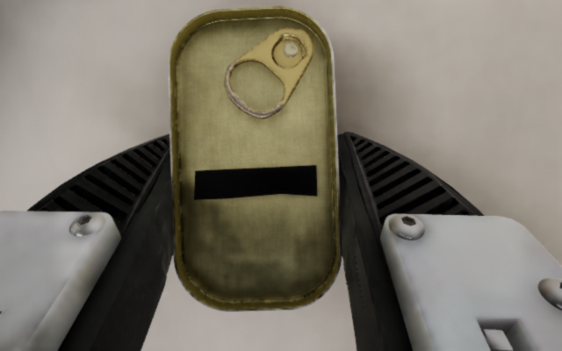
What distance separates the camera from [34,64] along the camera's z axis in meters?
0.16

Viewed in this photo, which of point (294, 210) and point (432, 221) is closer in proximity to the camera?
point (432, 221)

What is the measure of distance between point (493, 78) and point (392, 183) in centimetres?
11.6

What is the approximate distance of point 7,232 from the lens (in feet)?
0.22

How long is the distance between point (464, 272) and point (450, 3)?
0.538 ft

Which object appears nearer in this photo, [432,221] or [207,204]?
[432,221]

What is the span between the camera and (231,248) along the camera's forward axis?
0.10 metres

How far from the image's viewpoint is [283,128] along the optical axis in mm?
101

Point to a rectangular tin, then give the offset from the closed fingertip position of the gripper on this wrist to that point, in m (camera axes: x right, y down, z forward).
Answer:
(255, 250), offset (-0.001, 0.036, -0.031)

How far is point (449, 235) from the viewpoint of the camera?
0.211 ft

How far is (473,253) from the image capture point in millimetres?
60

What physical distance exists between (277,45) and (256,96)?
0.063 ft

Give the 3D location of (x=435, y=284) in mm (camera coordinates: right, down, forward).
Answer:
(28, 20, 54)

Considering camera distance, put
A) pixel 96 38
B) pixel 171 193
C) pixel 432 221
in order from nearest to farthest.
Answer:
pixel 432 221, pixel 171 193, pixel 96 38

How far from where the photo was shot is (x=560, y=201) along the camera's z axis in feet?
0.54

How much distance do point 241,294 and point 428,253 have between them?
0.06 metres

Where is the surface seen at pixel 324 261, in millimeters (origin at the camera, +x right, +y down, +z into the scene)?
(15, 29, 101)

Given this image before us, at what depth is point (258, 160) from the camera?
0.331 feet
